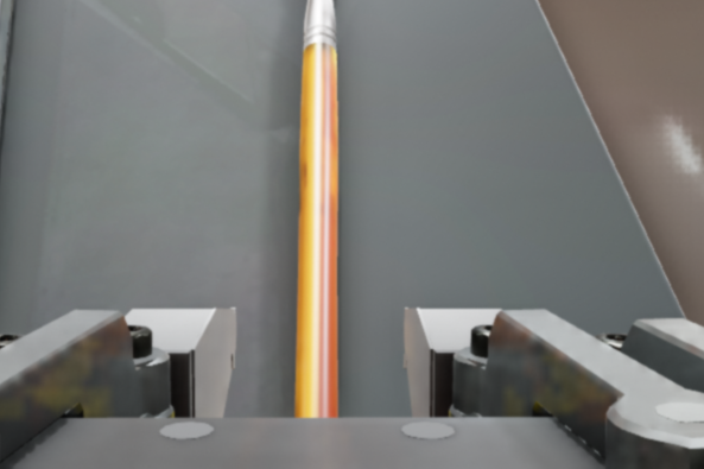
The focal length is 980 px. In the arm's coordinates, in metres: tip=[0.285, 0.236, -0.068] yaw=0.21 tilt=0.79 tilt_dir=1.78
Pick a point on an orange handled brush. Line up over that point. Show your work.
Orange handled brush: at (317, 312)
Spot straight below the gripper: (317, 375)
Error right in the image ≈ 0.000 m
Error up in the image ≈ 0.014 m
Image right, in the arm's axes = (cos(yaw), sin(yaw)) = (cos(0.21), sin(0.21)) = (0.978, 0.208)
Image up, in the arm's axes = (-sin(yaw), cos(yaw)) = (-0.208, 0.978)
Move = error right × image right + error up × image up = 0.000 × (0.978, 0.208) + 0.014 × (-0.208, 0.978) = (-0.003, 0.014) m
New position = tip + move = (0.285, 0.236) + (-0.003, 0.014) = (0.282, 0.250) m
Distance to move = √((-0.003)² + 0.014²) = 0.014 m
Lined up to begin with (within 0.02 m)? 0.014 < 0.02, so yes
